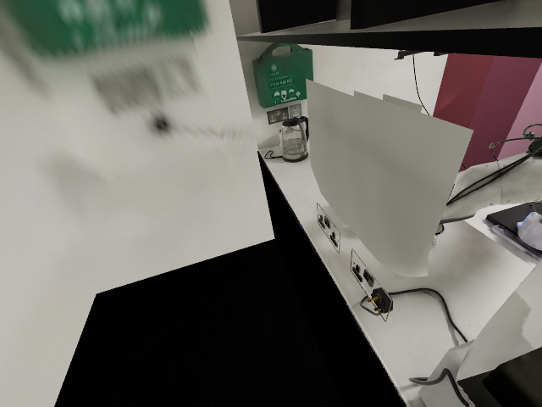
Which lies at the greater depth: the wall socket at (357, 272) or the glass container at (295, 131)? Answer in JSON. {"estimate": "glass container"}
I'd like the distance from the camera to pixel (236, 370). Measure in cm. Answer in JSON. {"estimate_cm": 142}
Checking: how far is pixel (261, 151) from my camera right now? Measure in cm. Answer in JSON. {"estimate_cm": 169}
